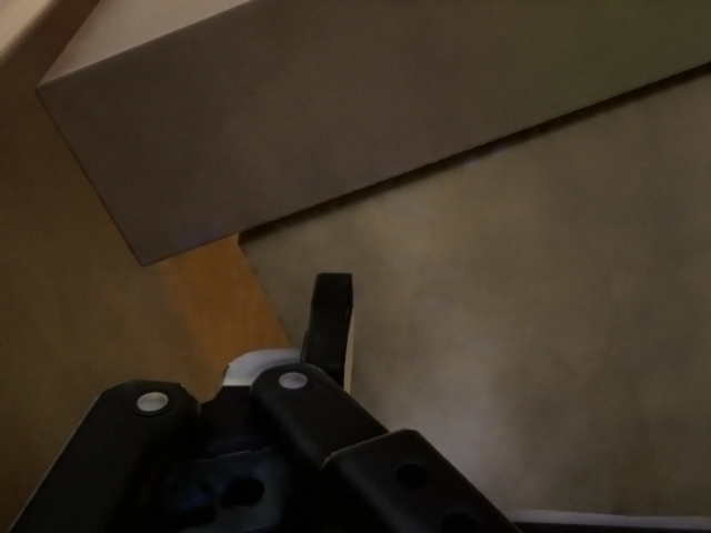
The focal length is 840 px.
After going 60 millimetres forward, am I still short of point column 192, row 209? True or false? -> false
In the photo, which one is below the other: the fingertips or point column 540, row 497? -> point column 540, row 497
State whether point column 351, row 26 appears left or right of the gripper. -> left
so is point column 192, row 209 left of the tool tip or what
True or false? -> true
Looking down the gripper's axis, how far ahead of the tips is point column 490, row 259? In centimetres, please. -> ~3.9 centimetres
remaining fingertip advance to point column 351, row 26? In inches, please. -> ~0.9 inches
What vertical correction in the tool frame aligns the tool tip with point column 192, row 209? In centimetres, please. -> 1.1 centimetres up
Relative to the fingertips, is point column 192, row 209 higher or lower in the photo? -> higher
